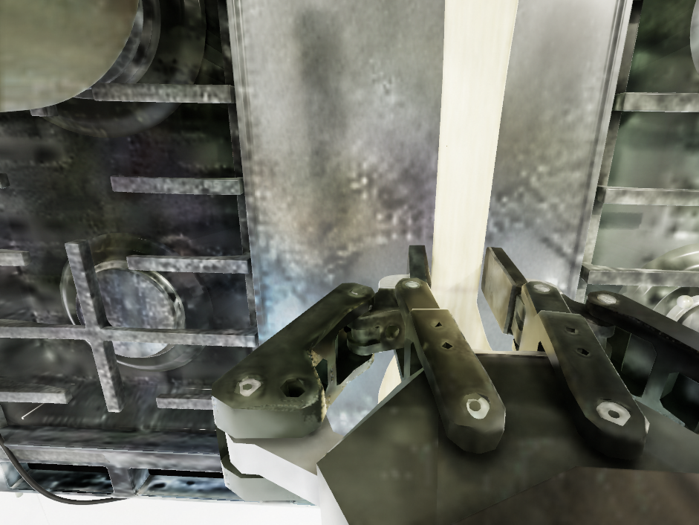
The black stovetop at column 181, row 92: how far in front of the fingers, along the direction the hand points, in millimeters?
86 millimeters
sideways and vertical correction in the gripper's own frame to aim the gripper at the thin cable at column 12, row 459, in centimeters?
left by 35.4 centimeters / down by 22.0 centimeters
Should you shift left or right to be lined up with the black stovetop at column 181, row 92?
left
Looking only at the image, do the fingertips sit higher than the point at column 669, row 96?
no
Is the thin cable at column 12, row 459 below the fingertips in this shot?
yes
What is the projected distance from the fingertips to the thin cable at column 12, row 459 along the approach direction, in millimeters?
71 millimeters
